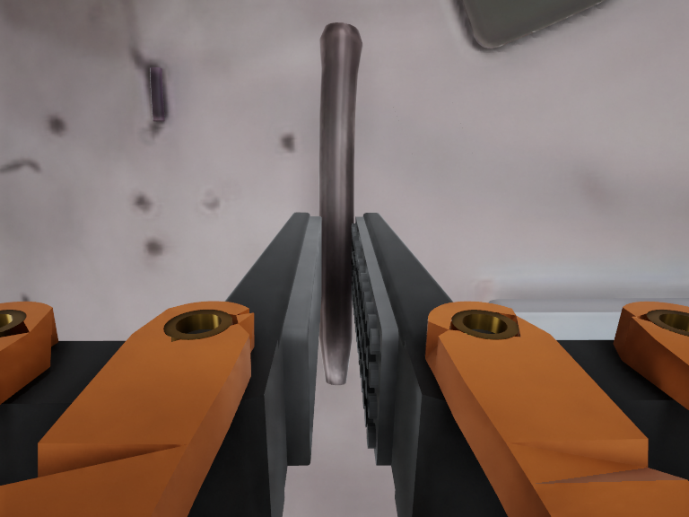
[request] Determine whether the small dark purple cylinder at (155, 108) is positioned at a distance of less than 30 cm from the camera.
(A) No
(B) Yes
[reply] B
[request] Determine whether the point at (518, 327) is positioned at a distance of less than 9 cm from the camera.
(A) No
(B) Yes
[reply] B
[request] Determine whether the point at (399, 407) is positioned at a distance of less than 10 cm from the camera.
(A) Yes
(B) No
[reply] A
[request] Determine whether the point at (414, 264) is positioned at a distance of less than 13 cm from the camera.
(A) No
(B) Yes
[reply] B
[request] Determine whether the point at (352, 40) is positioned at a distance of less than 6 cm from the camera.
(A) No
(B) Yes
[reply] A
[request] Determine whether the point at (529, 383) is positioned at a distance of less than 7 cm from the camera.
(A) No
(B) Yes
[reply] B
